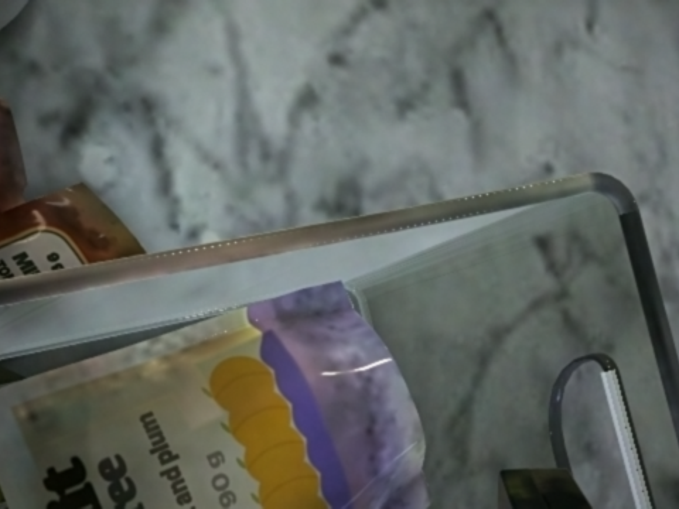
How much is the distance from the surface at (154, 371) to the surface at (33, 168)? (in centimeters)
6.6 cm
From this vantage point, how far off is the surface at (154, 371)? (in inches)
9.9 in
